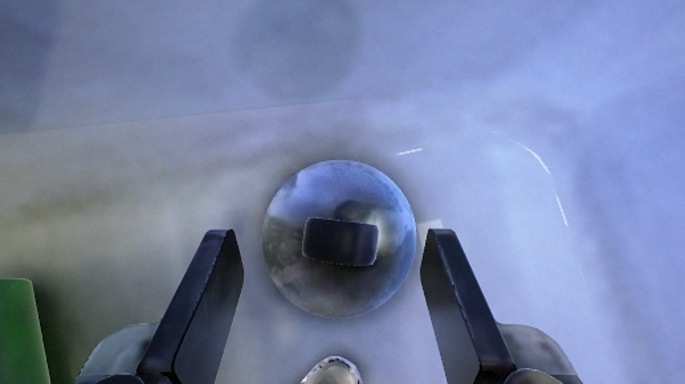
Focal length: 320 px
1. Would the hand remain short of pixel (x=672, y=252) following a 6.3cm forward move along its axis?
No
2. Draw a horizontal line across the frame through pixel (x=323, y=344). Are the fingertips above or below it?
Above
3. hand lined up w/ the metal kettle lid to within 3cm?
Yes
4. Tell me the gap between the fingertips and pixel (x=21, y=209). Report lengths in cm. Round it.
18
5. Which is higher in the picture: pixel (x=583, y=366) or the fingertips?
The fingertips
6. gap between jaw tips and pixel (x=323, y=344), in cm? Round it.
9
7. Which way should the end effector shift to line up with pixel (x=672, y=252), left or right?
right
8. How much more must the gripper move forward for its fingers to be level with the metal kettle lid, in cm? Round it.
2
